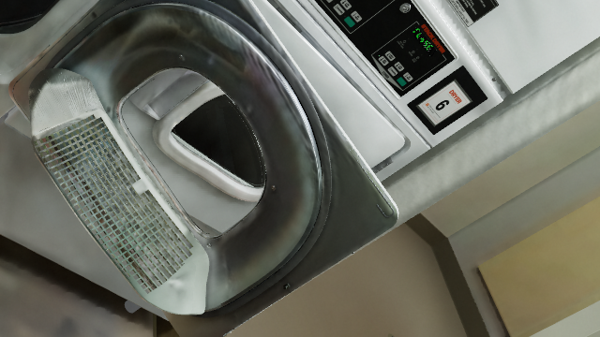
**Question:** Range to the spot at pixel (97, 65), in meters?
**Answer:** 1.151 meters

**Question:** What is the distance between the camera and the spot at pixel (108, 104), in meters?
**Answer:** 1.170 meters

**Question:** What's the camera's distance to the spot at pixel (45, 52), in meters?
**Answer:** 1.169 meters

**Question:** Need depth of the spot at pixel (373, 36) from the camera. [meters]
**Answer:** 1.287 meters

**Question:** So how far away from us is the spot at pixel (366, 201) in this picture, in meters?
**Answer:** 1.077 meters

**Question:** The spot at pixel (59, 126) is how far from the camera, in meters?
**Answer:** 1.115 meters

**Question:** In three-dimensional space, how far apart are the spot at pixel (45, 52) and the spot at pixel (59, 126), in meters?
**Answer:** 0.149 meters

